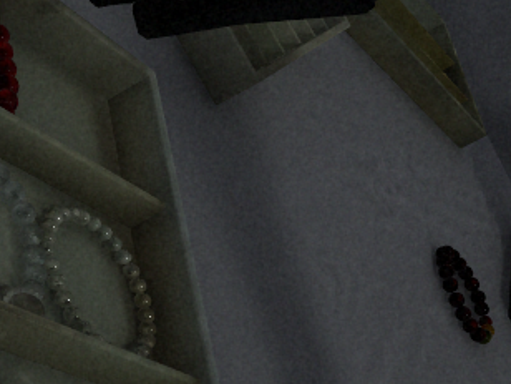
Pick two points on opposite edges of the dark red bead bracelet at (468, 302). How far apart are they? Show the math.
Real size: about 7.2 cm
Edge pixels: (440, 246), (489, 342)
Size in pixels = sqrt((489 - 440)^2 + (342 - 246)^2) = 108 px
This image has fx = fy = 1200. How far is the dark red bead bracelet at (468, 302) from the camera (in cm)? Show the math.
Distance from the camera = focal length * real size / size in pixels = 1200 * 7.2 / 108 = 80.0 cm
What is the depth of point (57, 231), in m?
0.425
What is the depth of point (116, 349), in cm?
38.7
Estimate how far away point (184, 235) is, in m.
0.456
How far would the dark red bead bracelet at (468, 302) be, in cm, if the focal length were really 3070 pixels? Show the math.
Distance from the camera = focal length * real size / size in pixels = 3070 * 7.2 / 108 = 204.7 cm
